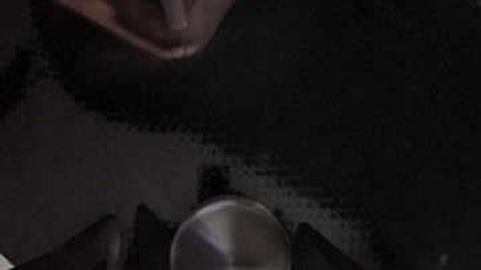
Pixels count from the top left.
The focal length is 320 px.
which way in the cam pic up or down so the jaws face the point at (12, 39) up
What left-right shift would put the TCP in line with the point at (12, 39), in millimetres? Positive means right. -102
Measure the gap from the fingertips to the point at (175, 0). (Unit: millimetres) 83
